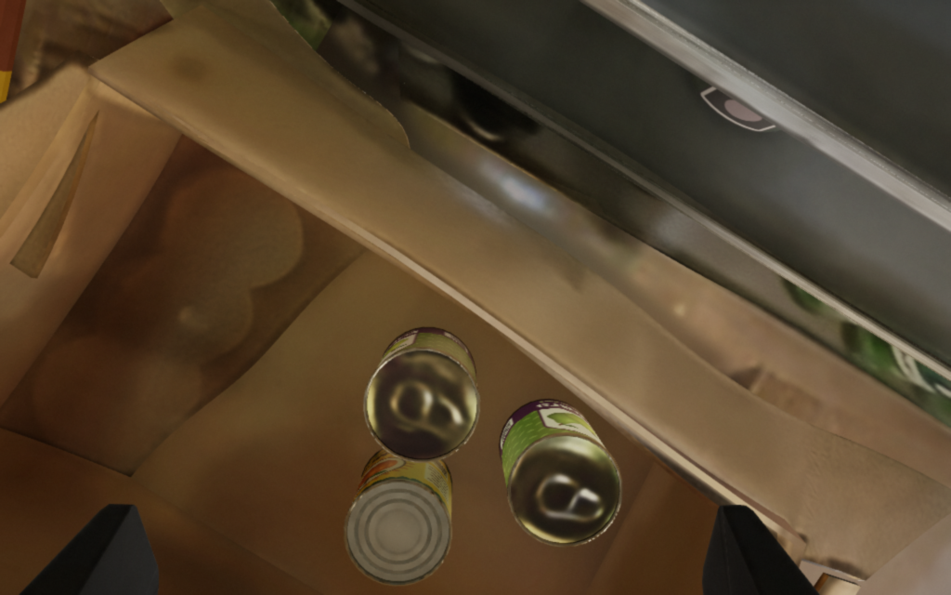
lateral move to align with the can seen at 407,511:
Left: 2.9 cm
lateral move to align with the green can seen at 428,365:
Left: 1.8 cm
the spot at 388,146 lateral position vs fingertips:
Left: 3.4 cm
